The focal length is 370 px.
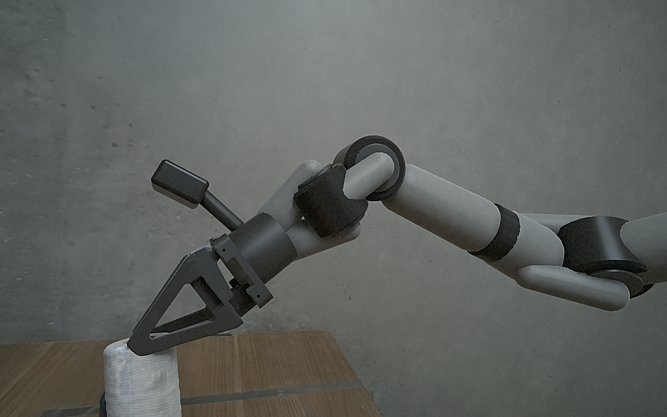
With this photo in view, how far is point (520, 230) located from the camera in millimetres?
390

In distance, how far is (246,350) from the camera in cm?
75.0

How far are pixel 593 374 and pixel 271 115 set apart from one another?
4.105ft

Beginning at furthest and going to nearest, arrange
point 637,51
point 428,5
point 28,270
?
point 637,51
point 428,5
point 28,270

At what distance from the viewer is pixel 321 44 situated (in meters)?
0.795

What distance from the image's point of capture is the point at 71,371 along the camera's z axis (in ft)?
2.054

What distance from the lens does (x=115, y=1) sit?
68.1cm

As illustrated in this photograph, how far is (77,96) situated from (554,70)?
110.8 cm

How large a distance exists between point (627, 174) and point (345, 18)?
94.7cm

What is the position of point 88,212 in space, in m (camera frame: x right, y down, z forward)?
(-0.474, 0.008, 0.713)

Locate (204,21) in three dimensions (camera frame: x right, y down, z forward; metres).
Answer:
(-0.254, -0.368, 0.727)

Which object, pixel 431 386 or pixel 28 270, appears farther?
pixel 431 386

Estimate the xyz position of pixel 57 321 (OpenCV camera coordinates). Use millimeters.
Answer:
(-541, 222, 722)

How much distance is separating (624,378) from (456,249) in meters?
0.812

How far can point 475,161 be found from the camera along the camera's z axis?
940 millimetres

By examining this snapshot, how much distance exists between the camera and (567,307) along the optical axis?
1.093m

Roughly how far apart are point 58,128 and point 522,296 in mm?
1171

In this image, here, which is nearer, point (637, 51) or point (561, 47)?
point (561, 47)

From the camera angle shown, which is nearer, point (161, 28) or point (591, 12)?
point (161, 28)

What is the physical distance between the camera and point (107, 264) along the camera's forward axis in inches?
28.89

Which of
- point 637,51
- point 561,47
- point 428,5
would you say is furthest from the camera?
point 637,51

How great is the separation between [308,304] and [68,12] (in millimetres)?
741

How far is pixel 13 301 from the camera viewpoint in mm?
697
